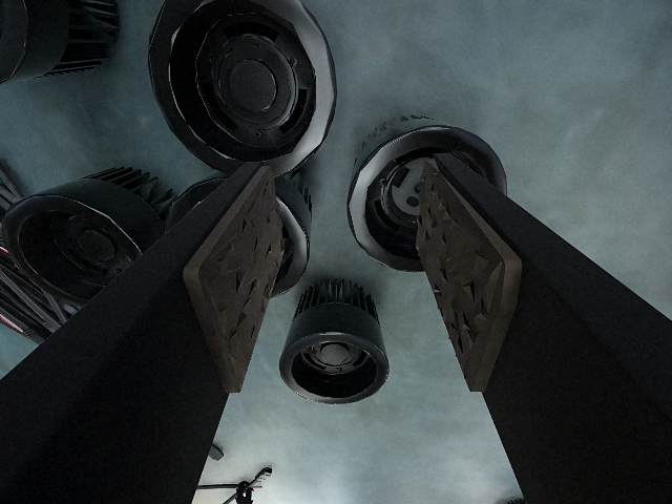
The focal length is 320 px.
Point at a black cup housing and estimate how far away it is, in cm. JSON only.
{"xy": [322, 360], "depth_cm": 19.1}
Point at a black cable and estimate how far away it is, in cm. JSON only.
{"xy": [17, 276], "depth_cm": 19.5}
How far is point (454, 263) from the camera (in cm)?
5.4
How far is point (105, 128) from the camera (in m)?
0.159
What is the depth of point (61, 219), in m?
0.146
